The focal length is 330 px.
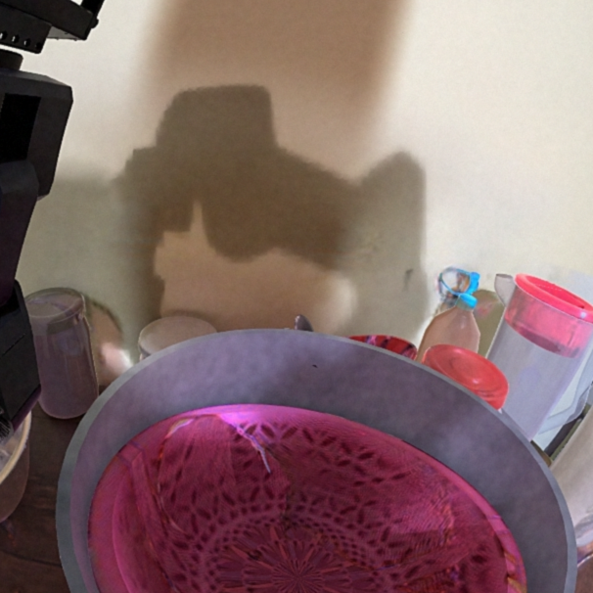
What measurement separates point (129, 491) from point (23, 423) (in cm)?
12.6

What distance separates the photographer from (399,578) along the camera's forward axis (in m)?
0.181

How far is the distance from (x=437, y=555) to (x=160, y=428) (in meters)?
0.236

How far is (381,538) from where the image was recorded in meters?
0.224

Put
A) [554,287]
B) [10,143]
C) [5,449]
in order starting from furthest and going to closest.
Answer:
[554,287] > [5,449] > [10,143]

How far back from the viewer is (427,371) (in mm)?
273

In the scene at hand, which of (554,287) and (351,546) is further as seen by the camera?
(554,287)

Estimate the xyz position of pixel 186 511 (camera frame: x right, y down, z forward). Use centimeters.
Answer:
(-8.9, 16.4, 20.7)

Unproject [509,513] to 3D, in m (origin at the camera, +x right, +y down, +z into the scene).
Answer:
(0.160, 0.167, 0.173)

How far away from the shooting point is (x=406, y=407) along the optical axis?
28.4 centimetres

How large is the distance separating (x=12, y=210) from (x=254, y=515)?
0.280 metres

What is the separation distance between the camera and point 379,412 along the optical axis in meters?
0.295

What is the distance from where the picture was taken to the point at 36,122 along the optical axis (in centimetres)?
7.1

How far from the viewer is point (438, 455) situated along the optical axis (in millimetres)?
256

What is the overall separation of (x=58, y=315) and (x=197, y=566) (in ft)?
0.841

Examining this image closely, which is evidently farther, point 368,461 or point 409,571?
point 368,461

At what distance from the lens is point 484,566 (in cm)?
13.8

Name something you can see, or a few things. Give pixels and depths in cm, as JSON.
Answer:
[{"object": "pink plastic basket", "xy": [200, 518], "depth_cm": 21.2}, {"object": "water jug", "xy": [549, 340], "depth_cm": 26.8}]
